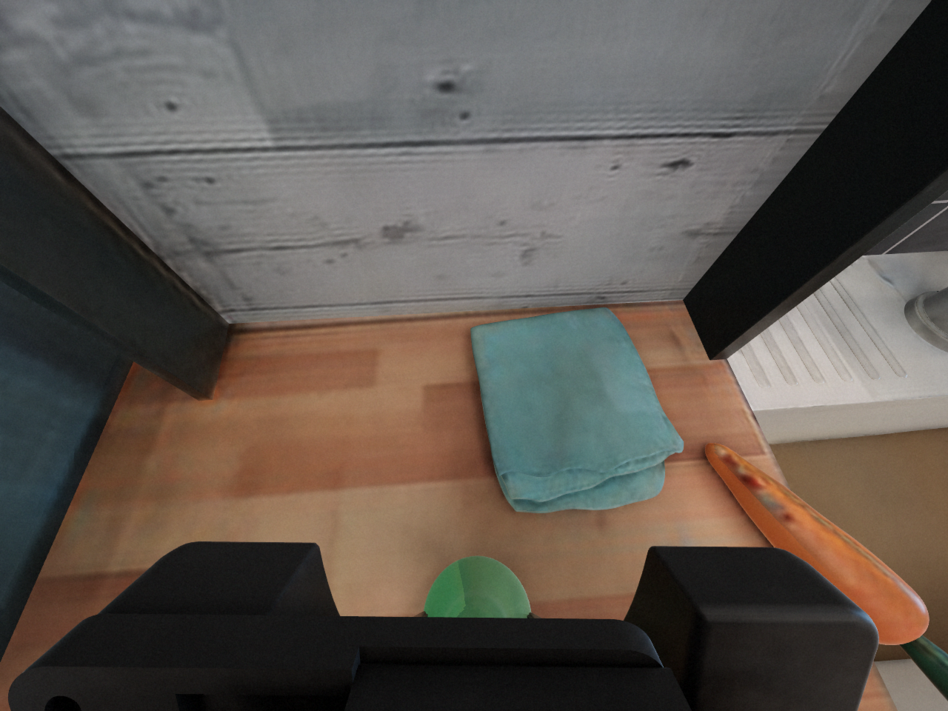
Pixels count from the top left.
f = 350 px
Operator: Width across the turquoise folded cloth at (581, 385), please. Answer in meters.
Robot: 0.105m
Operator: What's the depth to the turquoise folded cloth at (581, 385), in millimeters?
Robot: 214mm
